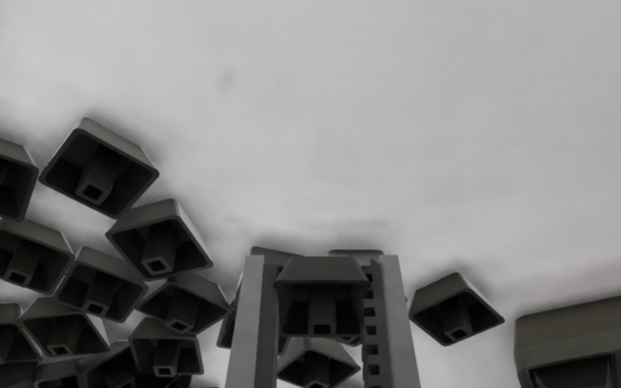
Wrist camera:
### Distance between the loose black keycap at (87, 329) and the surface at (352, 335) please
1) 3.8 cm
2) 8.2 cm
2

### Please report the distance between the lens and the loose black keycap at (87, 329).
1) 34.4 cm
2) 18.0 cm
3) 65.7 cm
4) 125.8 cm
2

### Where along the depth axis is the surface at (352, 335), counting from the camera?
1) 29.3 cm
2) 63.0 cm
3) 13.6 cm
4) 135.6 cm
3

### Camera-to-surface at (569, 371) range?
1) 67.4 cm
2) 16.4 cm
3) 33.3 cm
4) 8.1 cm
2

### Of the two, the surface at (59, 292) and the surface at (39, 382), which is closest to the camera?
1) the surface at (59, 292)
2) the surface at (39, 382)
1

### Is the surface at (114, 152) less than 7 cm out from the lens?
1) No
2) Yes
1

